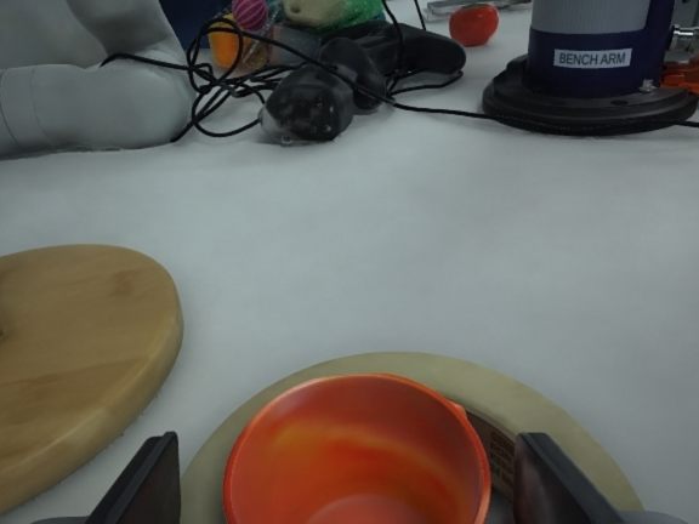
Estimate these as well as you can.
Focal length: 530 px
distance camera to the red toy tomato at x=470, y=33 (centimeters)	64.8
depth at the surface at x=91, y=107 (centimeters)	43.1
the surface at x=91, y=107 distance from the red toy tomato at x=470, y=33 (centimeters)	44.4
